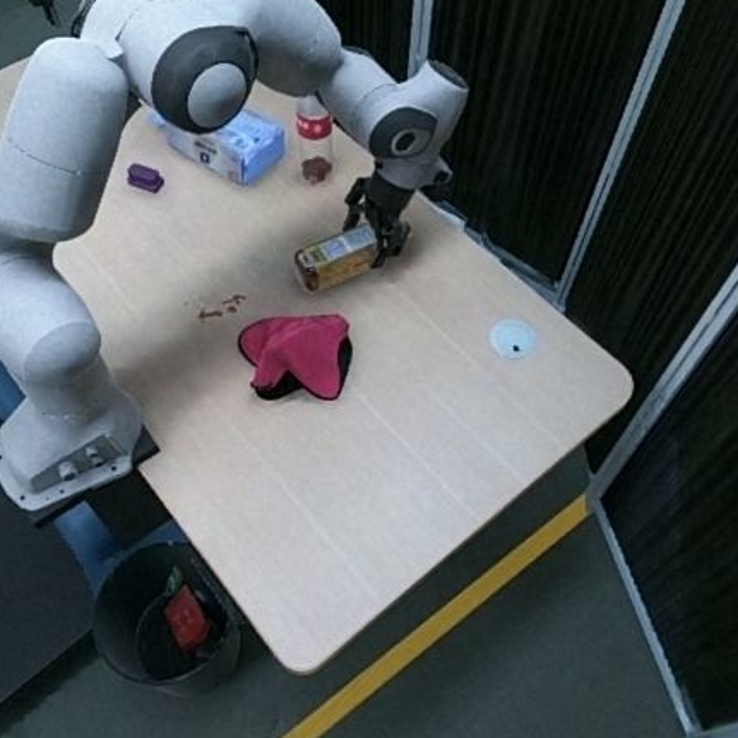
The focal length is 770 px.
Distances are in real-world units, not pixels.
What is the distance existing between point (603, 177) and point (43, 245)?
115.9cm

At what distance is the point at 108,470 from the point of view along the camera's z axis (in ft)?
3.647

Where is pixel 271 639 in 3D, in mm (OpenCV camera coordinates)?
(-130, 357, 1018)

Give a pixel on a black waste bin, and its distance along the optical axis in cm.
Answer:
(132,608), 151.1 cm

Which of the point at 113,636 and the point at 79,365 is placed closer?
the point at 79,365

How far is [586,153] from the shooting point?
1588 mm

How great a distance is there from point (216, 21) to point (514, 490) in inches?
29.19

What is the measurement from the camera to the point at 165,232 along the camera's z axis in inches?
54.36

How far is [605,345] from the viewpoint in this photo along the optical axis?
157.0 centimetres

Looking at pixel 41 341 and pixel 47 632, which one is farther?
pixel 47 632

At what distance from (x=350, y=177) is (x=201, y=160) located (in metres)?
0.288

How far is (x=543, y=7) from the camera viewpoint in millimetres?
1439

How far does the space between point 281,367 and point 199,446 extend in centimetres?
17.3

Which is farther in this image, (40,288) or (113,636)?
(113,636)

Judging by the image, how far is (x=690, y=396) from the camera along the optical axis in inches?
48.30

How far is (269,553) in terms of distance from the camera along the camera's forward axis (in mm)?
1078

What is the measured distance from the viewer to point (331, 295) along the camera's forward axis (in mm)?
1313

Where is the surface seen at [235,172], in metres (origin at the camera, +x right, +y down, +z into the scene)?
(-0.249, -0.366, 1.415)
